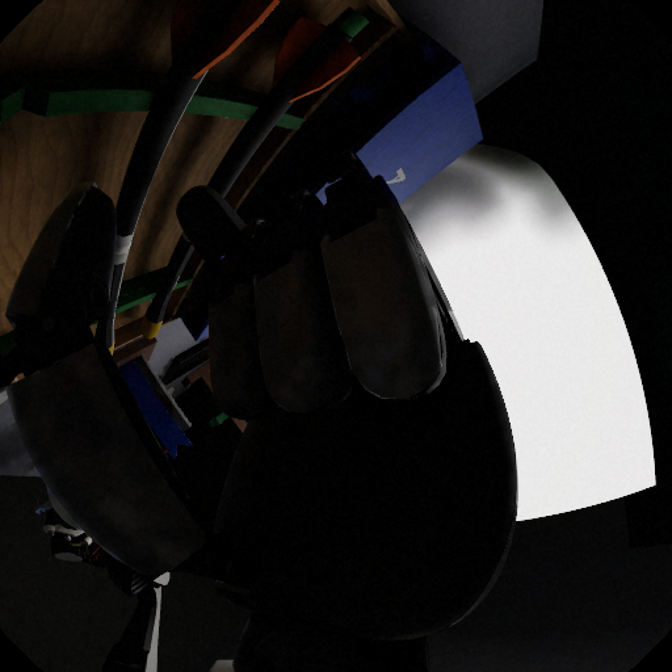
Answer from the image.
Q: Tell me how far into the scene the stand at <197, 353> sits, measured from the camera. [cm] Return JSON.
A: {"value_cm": 52.6}
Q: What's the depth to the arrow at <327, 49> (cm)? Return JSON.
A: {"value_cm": 7.9}
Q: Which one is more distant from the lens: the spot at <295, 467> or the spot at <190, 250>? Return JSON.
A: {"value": "spot at <190, 250>"}
